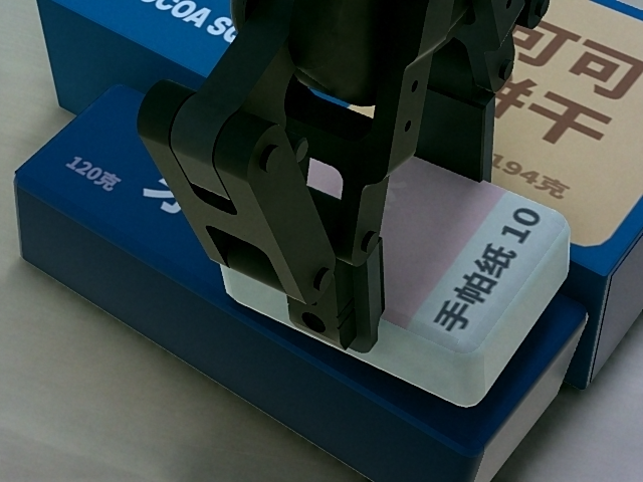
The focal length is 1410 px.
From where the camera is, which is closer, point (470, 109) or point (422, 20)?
point (422, 20)

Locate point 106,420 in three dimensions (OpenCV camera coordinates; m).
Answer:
(-0.061, 0.051, 0.399)

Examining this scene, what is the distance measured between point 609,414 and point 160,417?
0.413 ft

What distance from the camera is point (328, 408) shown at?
37.1 centimetres

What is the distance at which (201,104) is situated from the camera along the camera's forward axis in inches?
9.71

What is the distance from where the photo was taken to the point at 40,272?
437 mm

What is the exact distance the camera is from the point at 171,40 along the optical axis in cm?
42.9

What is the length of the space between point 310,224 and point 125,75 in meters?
0.189

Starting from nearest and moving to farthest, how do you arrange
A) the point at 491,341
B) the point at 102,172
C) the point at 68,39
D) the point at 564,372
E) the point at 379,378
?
the point at 491,341, the point at 379,378, the point at 564,372, the point at 102,172, the point at 68,39

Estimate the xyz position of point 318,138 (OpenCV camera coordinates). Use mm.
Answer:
(-1, -21, 288)

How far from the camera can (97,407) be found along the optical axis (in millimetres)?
402

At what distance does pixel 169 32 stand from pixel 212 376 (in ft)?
0.354

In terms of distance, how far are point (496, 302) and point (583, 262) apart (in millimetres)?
44

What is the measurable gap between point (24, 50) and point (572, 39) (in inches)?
7.94

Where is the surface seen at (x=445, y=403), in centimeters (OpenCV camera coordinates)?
(3.1, 4.0, 35.0)

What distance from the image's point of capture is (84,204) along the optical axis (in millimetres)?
401

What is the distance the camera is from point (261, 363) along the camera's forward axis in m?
0.379

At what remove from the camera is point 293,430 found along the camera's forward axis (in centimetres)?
38.9

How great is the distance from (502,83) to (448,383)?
0.073 meters

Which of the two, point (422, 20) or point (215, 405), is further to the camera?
point (215, 405)

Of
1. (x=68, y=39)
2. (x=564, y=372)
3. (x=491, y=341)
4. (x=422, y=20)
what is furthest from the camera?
(x=68, y=39)

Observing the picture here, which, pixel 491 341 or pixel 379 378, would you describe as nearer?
pixel 491 341

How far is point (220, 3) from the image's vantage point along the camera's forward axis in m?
0.440
